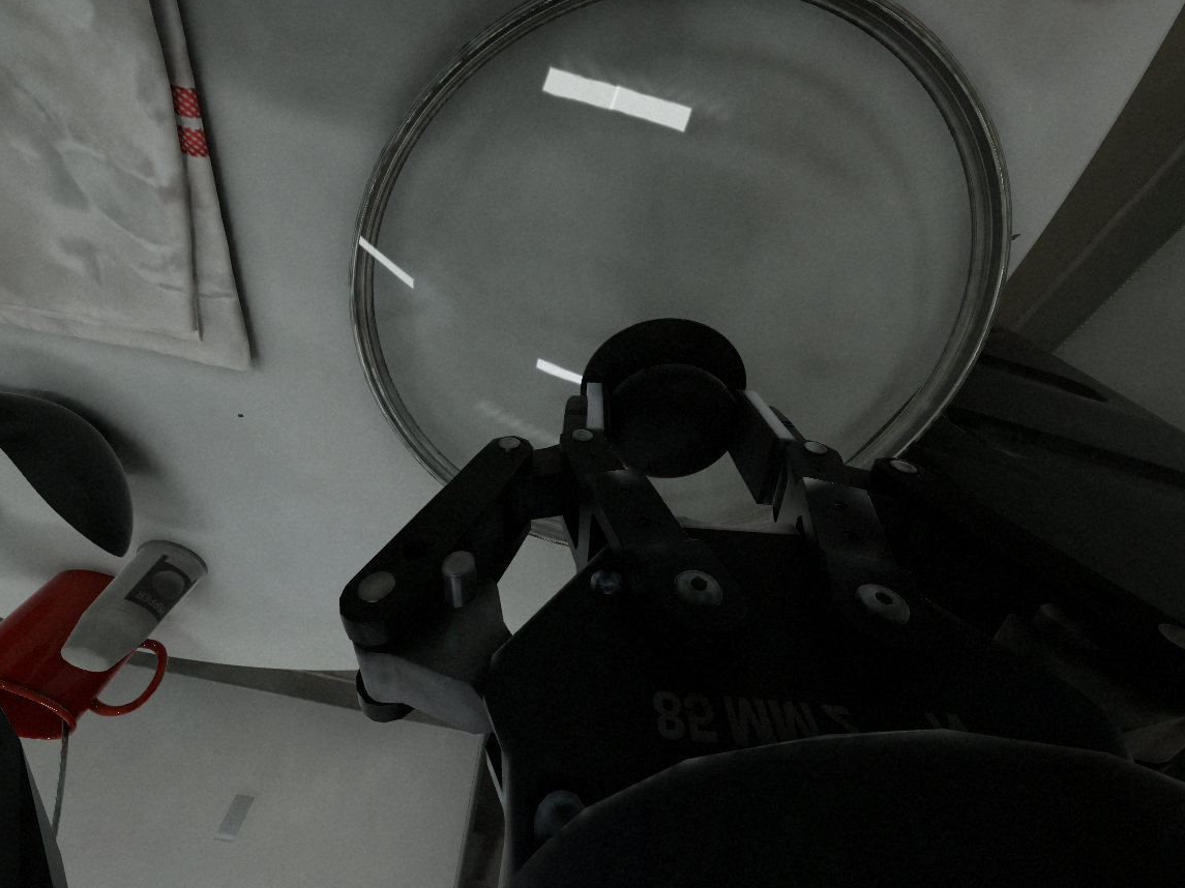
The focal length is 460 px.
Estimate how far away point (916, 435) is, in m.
0.20
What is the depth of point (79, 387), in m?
0.25
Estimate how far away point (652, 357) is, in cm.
15.5
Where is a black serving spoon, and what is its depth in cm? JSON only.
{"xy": [88, 477], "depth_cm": 23.6}
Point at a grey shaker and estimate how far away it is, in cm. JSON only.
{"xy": [97, 633], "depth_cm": 27.4}
